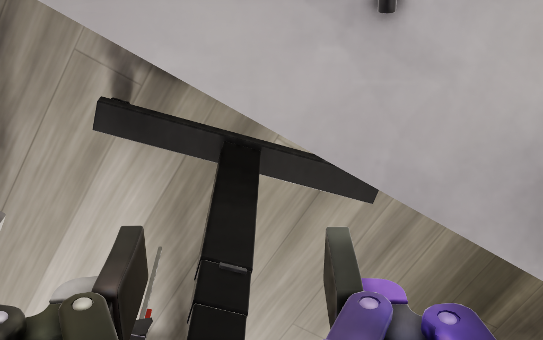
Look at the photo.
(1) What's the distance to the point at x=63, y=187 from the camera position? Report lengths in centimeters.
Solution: It's about 136.3 cm away.
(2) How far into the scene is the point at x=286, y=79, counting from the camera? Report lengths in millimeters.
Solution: Depth: 337 mm.
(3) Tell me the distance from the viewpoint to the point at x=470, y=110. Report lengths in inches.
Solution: Approximately 13.5 in.
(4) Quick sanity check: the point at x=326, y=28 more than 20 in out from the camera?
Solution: No.
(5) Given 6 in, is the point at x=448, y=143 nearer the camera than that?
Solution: No.
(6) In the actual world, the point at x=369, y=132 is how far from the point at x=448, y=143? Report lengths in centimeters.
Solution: Approximately 4.8 cm.
